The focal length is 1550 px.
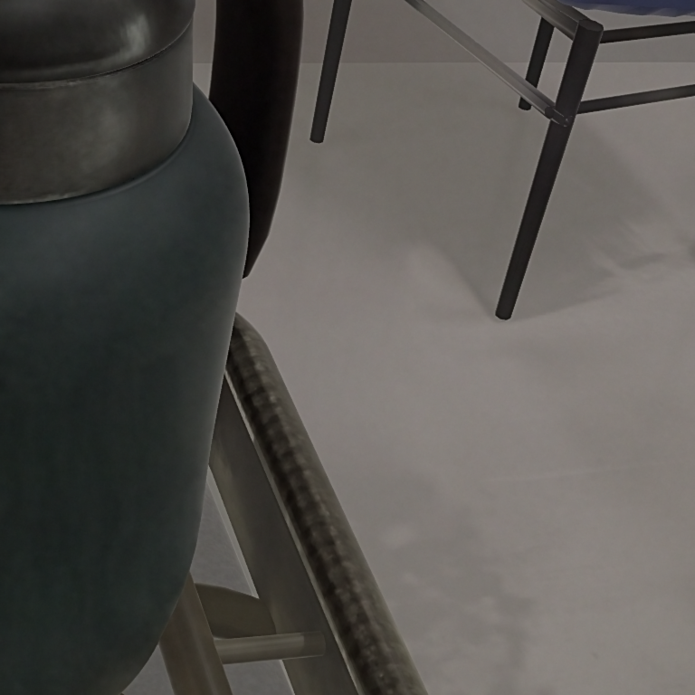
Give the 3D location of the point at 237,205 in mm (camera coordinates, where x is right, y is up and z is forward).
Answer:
(-26, 34, 369)

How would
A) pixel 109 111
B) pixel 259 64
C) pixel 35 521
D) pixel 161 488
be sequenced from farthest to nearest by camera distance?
pixel 259 64, pixel 161 488, pixel 35 521, pixel 109 111

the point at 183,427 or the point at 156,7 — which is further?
the point at 183,427

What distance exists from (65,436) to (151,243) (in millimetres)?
48

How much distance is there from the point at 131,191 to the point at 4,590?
103mm

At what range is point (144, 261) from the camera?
337mm

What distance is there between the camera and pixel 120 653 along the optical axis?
411 mm

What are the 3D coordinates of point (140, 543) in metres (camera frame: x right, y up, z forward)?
(-0.052, -0.049, 0.389)

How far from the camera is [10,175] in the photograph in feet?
1.049

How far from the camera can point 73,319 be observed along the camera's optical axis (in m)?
0.328

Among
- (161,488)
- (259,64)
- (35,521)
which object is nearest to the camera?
(35,521)

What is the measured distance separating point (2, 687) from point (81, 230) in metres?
0.129

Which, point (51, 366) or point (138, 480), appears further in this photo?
point (138, 480)

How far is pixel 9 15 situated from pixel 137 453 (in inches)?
4.35

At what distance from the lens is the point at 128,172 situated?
0.338 meters

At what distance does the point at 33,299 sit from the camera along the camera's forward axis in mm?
323

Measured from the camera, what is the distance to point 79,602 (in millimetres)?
383

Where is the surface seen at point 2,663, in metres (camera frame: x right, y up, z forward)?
(-0.085, -0.078, 0.383)

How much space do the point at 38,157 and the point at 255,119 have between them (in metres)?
0.136

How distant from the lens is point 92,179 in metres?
0.331

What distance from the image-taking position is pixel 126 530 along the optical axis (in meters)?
0.380

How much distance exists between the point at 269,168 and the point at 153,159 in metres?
0.115

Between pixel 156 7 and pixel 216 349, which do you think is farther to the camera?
pixel 216 349
